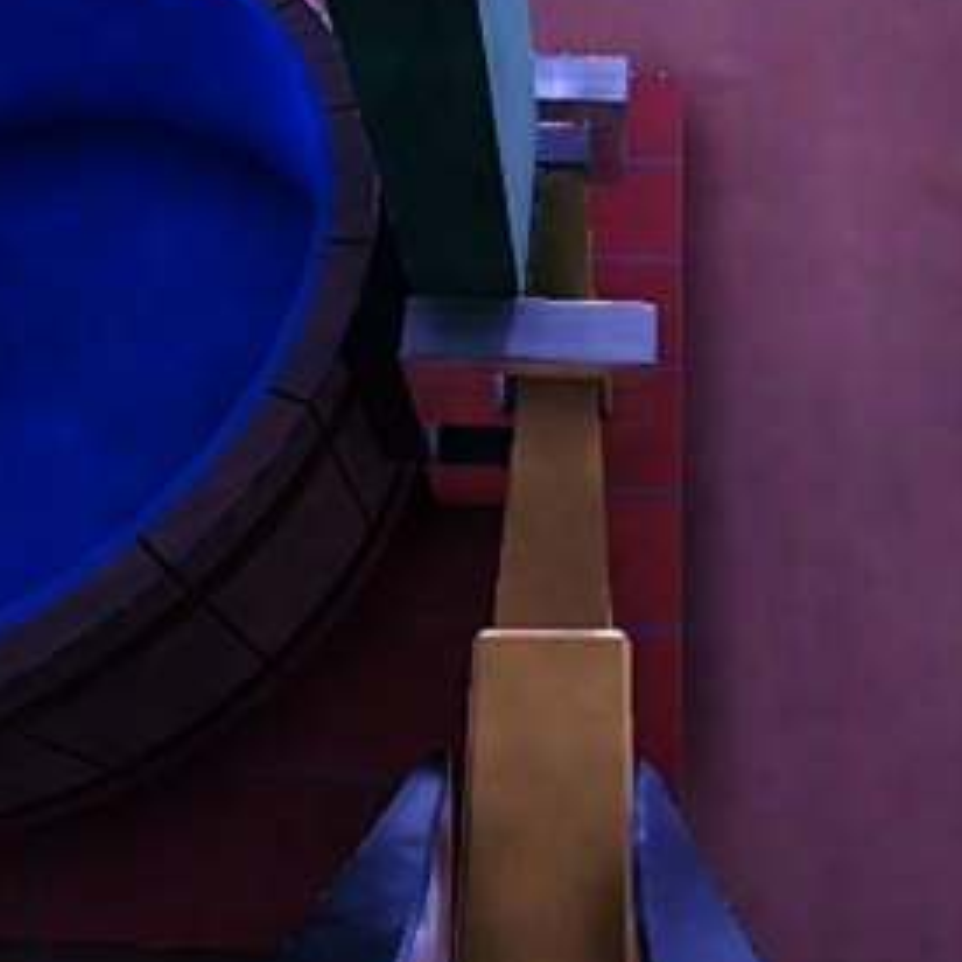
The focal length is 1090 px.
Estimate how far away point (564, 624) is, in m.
0.106
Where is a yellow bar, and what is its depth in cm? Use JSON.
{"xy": [529, 837], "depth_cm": 9.5}
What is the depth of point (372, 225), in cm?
12.4
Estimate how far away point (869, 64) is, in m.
0.211
